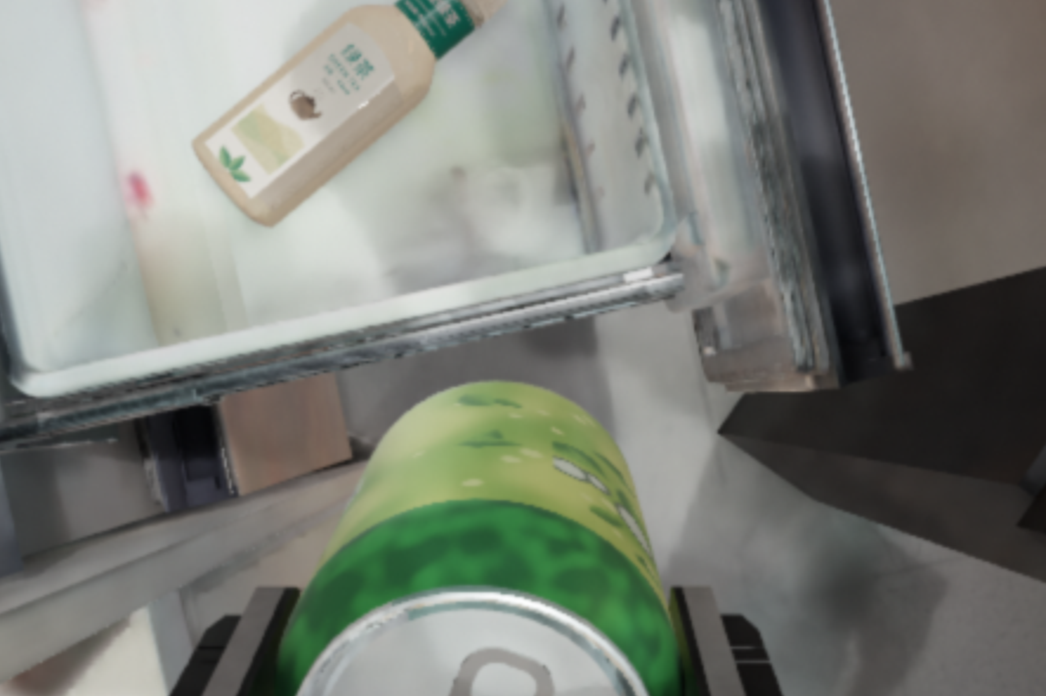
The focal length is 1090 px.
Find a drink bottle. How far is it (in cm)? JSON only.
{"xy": [293, 128], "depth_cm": 61.6}
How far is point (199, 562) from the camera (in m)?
0.50
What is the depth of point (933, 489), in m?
0.65
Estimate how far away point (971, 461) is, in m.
0.55
